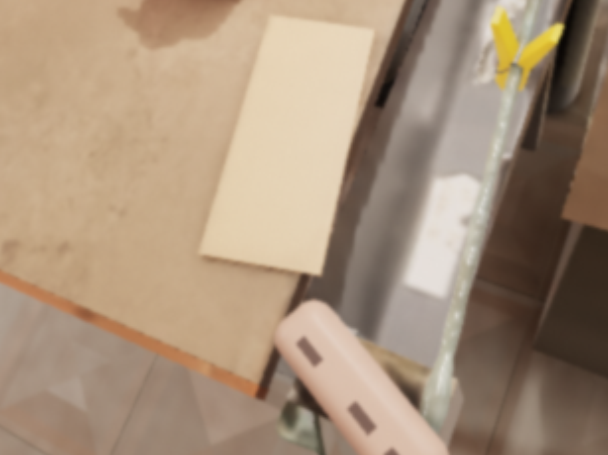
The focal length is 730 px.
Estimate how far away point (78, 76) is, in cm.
46.5
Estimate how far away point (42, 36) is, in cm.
48.7
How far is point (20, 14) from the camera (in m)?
0.50
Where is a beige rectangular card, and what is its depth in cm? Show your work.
Position in the image: (300, 119)
Opposite edges: (259, 265), (313, 21)
Span in the image = sqrt((313 - 259)^2 + (265 - 21)^2) = 250 px
Physical span ≈ 14.6 cm
Distance = focal length * physical span / span in the image = 730 * 14.6 / 250 = 42.6 cm
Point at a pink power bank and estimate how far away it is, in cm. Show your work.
Position in the image: (325, 359)
Opposite edges: (332, 423), (389, 377)
Span in the image = sqrt((389 - 332)^2 + (423 - 377)^2) = 73 px
Physical span ≈ 3.0 cm
Distance = focal length * physical span / span in the image = 730 * 3.0 / 73 = 30.0 cm
